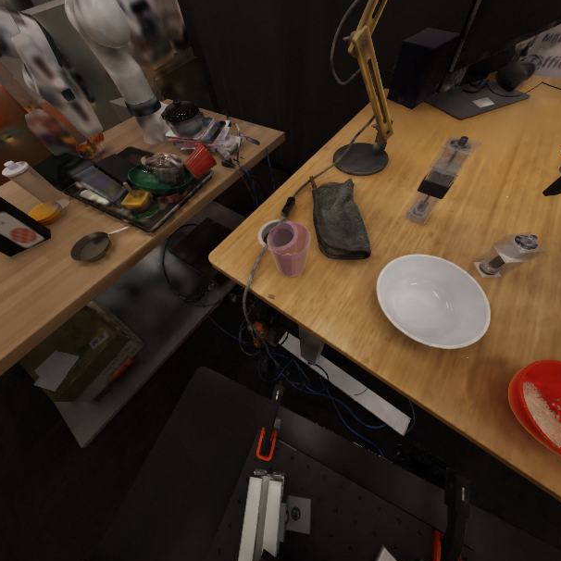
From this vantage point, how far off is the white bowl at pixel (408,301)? Somewhere near 35.9cm.
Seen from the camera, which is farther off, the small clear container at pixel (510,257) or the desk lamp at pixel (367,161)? The desk lamp sits farther back.
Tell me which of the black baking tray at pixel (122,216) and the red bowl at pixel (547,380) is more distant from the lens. The more distant is the black baking tray.
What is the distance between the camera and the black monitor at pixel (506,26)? That's 49.3cm.
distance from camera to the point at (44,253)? The depth is 63.2cm.
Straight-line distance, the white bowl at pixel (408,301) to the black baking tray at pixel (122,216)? Approximately 84.3cm.
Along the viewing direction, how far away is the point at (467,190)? Close to 48.0cm.
